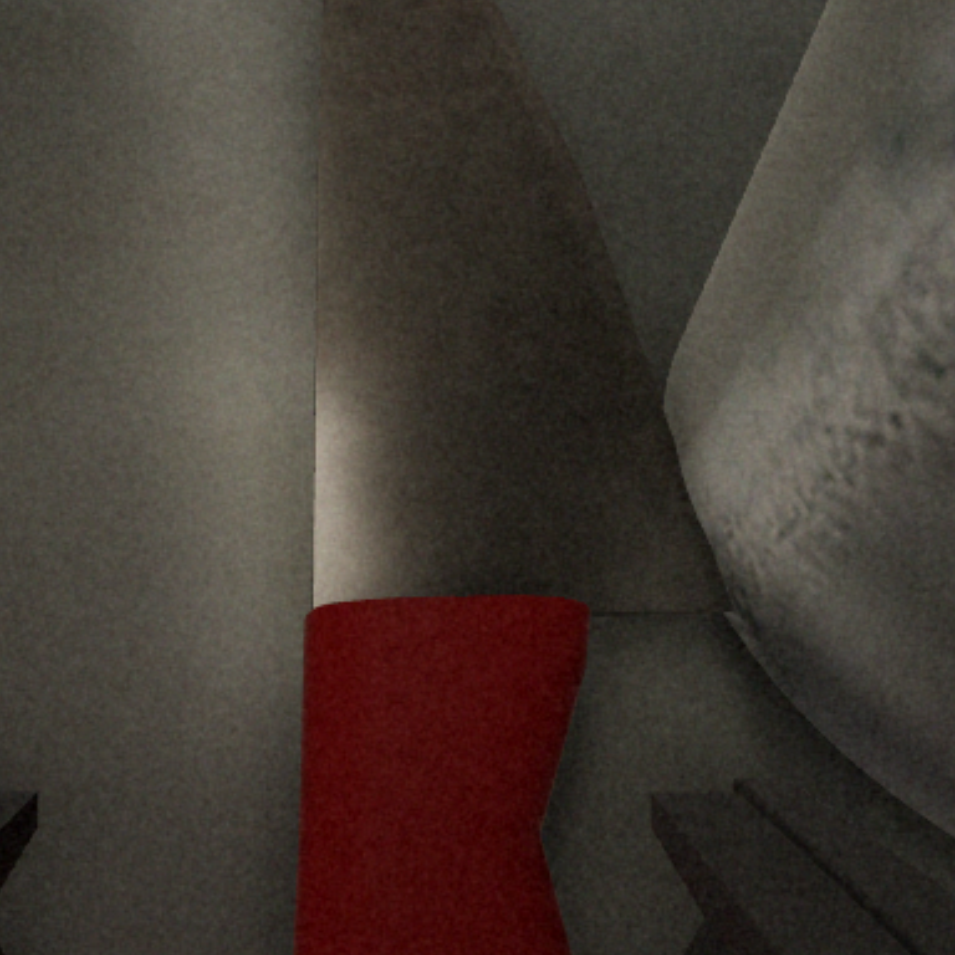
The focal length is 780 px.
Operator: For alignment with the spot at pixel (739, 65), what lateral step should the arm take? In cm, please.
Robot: 8.8 right
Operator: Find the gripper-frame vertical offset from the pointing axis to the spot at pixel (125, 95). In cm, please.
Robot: 11.8 up
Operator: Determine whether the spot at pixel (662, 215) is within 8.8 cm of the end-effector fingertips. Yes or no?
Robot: No.
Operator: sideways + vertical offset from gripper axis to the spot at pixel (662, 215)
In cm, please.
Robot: 5.9 right; 8.6 up
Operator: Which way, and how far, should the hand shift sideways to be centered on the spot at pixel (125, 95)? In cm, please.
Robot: 5.3 left
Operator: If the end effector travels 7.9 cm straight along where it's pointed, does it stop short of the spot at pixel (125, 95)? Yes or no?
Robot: Yes.
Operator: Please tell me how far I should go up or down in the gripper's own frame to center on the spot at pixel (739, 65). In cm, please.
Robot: 13.0 up
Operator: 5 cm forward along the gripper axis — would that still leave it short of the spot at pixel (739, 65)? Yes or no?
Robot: Yes.
